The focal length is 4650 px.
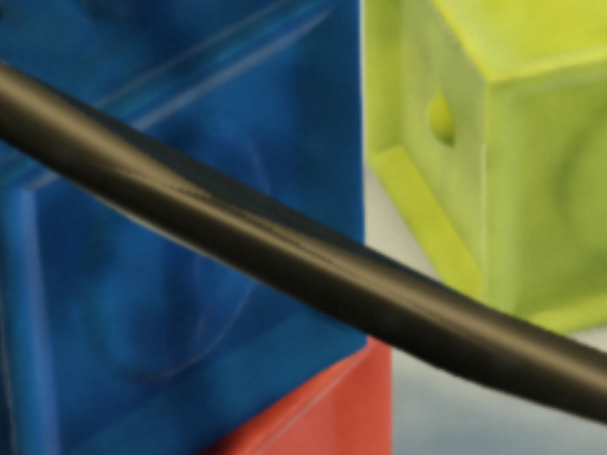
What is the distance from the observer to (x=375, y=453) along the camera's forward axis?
57.3 cm

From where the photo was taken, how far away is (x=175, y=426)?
1.774ft

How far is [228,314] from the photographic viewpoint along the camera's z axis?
54.0 centimetres

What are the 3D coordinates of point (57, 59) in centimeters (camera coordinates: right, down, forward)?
(-2.7, -1.9, 52.0)

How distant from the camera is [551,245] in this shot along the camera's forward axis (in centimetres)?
72.2

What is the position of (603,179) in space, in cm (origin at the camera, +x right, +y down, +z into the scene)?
(4.6, -0.7, 71.5)

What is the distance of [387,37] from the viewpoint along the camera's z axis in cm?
74.5

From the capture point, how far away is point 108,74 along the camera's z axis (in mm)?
519

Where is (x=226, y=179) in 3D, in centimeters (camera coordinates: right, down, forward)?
(-0.6, -0.3, 34.0)

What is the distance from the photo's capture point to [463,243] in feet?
2.41

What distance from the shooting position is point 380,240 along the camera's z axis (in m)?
0.75

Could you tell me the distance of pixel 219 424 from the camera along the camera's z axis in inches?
21.44
